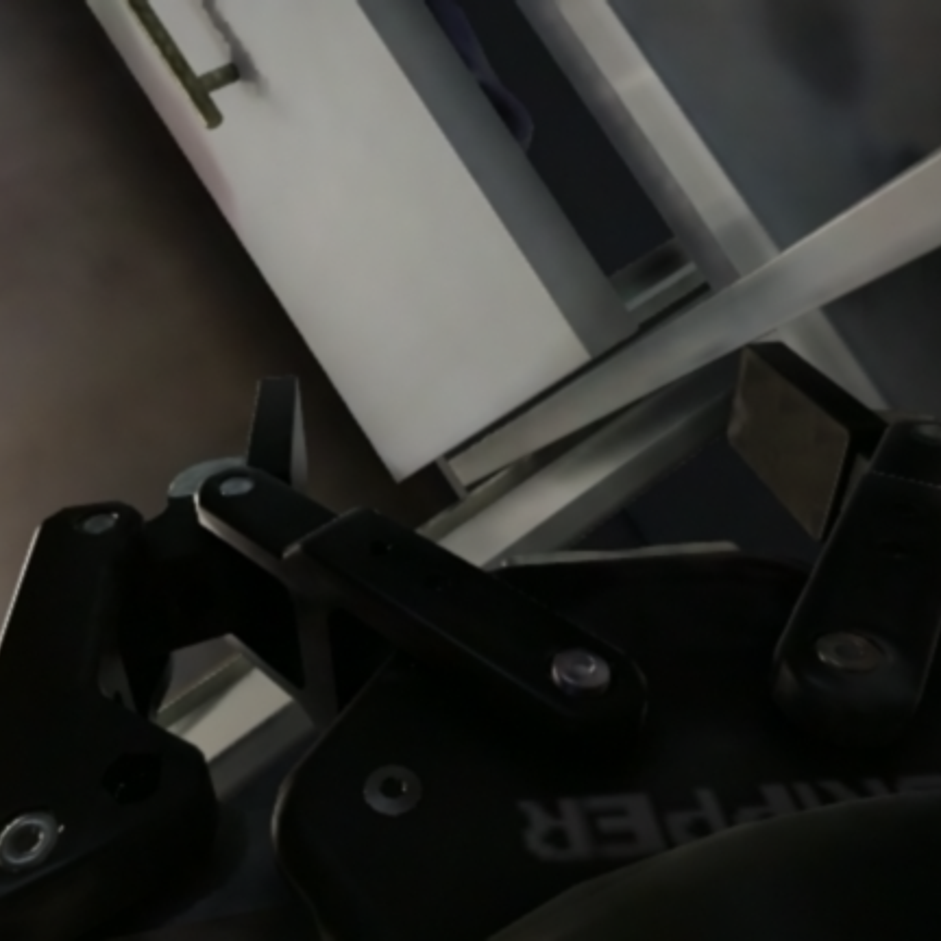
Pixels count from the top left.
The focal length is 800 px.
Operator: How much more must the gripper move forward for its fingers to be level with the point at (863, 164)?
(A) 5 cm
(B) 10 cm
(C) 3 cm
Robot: (B)
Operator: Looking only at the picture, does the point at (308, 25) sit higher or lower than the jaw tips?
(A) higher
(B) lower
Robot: (A)
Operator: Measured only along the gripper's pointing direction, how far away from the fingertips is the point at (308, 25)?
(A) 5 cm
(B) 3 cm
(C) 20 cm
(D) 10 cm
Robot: (C)
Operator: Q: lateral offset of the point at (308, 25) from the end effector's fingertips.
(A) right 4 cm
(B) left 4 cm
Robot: (B)
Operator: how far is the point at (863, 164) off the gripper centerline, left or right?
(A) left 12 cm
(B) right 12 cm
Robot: (B)
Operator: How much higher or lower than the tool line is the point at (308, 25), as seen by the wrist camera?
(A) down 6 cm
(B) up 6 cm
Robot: (B)
